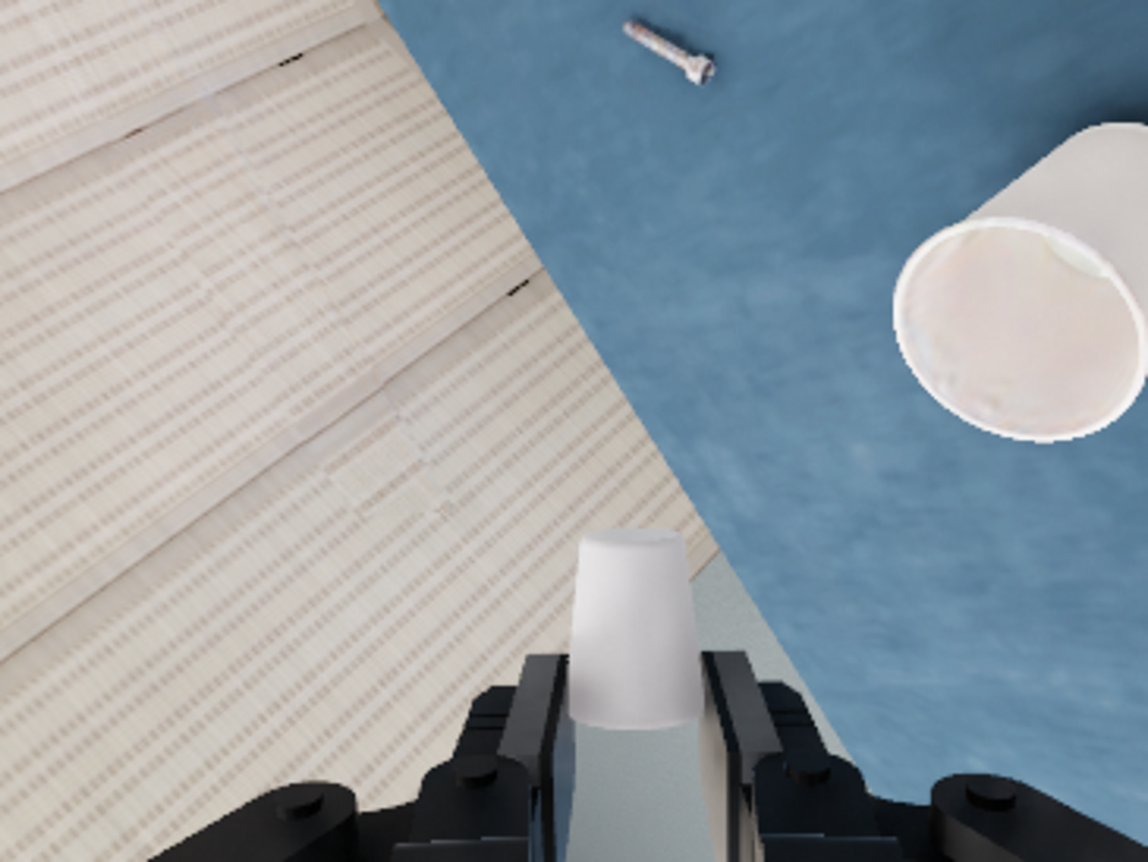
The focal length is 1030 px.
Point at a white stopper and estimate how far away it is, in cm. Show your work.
Pixel: (633, 684)
Opposite edges: (636, 529), (636, 729)
Size in the image = 729 - 529 = 200 px
Actual size ≈ 2.8 cm
Depth = focal length * actual size / size in the image = 1030 * 2.8 / 200 = 14.4 cm
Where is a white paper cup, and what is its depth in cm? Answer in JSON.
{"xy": [1042, 281], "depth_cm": 35.7}
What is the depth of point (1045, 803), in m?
0.106
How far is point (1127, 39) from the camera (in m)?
0.313
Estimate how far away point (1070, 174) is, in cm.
30.0
